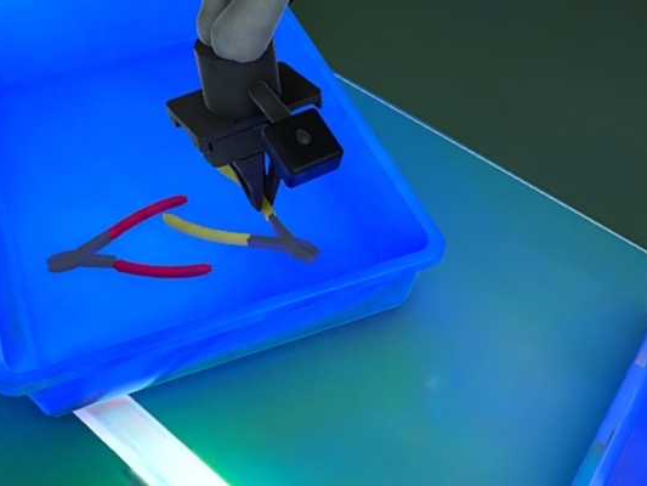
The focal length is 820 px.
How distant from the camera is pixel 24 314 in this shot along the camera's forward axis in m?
0.62

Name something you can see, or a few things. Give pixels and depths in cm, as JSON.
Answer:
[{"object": "yellow handled cutters", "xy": [287, 244], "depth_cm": 64.3}, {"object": "red handled cutters", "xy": [77, 258], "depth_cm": 66.2}]

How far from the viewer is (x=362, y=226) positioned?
0.69 m

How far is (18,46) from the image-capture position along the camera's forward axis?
81.4cm

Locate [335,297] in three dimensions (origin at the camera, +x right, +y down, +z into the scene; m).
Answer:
(0.008, 0.037, 0.564)

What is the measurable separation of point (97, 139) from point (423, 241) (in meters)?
0.34

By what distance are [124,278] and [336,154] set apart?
0.721 feet

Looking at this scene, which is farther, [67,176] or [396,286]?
[67,176]

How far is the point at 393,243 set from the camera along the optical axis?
0.64 m

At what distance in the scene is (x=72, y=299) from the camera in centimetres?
64.5

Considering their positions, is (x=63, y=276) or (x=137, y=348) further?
(x=63, y=276)

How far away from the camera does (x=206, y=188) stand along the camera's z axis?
72.9 cm

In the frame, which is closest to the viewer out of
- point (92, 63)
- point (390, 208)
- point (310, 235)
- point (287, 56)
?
point (390, 208)

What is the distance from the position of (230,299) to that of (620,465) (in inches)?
12.18

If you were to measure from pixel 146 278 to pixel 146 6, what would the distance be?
0.32 meters

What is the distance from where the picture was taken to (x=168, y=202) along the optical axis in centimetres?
70.4

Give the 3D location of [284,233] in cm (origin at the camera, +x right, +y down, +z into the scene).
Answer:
(-3.0, -0.7, 64.9)

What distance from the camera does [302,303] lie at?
21.81 inches
